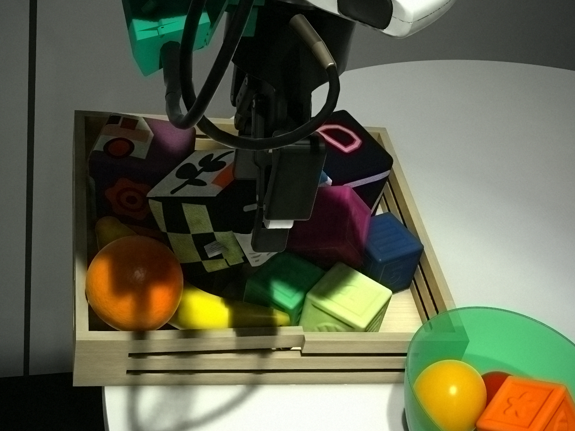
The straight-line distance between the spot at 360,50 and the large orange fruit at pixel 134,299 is 776 mm.
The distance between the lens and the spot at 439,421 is 709 mm.
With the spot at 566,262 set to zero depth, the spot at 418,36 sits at 445 mm.
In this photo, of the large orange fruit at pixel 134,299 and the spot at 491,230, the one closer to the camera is the large orange fruit at pixel 134,299.
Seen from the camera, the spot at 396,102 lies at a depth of 1123 mm.
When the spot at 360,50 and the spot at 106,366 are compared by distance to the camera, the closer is the spot at 106,366.
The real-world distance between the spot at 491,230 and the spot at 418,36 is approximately 503 mm.
